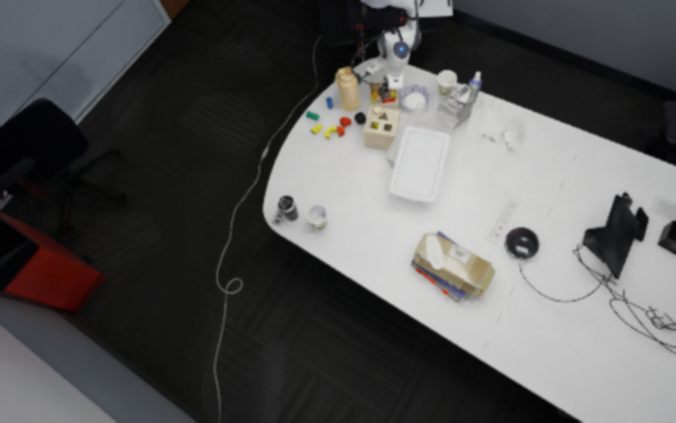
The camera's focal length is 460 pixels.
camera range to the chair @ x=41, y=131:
2.63 m
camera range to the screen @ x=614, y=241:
1.74 m
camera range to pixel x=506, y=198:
1.99 m
